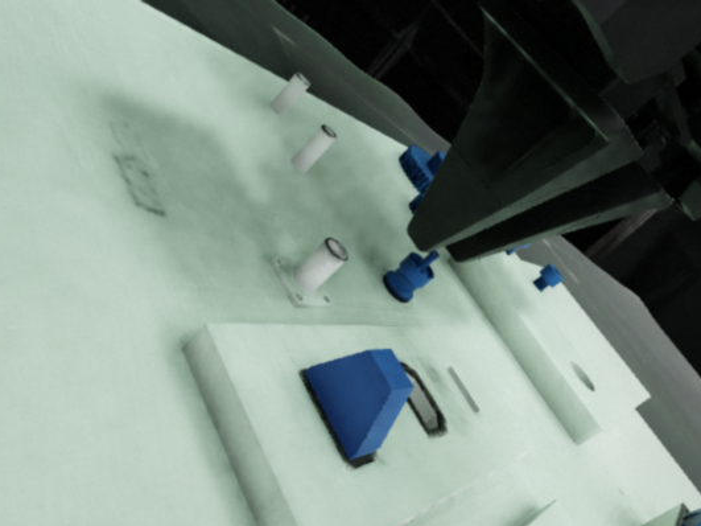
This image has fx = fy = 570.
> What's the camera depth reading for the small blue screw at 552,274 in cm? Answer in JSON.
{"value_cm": 32.8}
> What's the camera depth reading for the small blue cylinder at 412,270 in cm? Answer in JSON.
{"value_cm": 20.5}
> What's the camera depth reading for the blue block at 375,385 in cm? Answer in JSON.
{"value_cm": 11.5}
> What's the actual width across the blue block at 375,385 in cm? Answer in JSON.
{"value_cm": 1.9}
